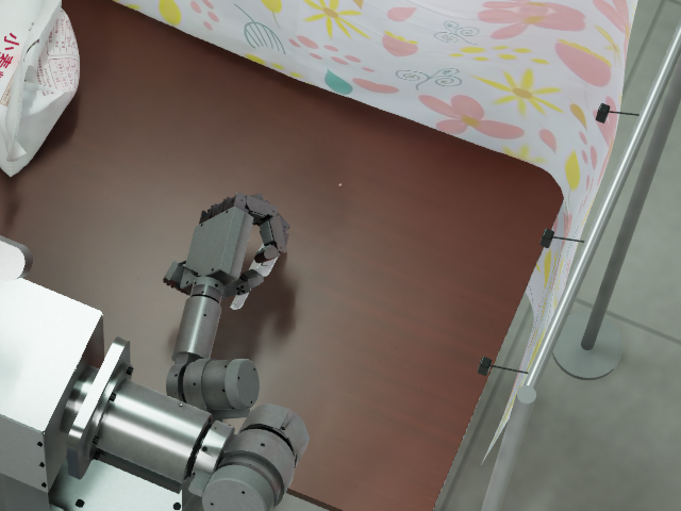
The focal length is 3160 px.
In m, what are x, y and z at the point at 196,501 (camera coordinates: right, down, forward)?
(-0.183, 0.313, 4.015)

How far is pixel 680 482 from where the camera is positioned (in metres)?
5.21

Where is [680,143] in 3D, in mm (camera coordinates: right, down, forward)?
(587, -194, 5453)

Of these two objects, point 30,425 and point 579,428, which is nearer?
point 30,425

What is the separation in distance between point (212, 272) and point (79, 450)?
1.580 ft

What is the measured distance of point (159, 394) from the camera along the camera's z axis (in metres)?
3.90

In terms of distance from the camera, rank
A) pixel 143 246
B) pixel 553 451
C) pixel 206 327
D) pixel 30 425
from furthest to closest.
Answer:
pixel 553 451, pixel 143 246, pixel 206 327, pixel 30 425

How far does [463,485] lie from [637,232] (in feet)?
1.81

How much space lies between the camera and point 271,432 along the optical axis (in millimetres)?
3902

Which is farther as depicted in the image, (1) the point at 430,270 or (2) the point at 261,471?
(1) the point at 430,270

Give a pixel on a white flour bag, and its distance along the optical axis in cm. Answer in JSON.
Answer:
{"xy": [23, 84], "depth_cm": 445.3}

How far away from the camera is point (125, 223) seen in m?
4.53

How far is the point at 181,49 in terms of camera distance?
4.65 metres

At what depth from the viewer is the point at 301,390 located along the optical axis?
14.594 ft

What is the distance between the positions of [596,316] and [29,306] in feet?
4.94

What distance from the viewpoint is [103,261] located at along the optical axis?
177.48 inches

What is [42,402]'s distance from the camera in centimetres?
382.0

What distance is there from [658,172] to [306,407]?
3.962 ft
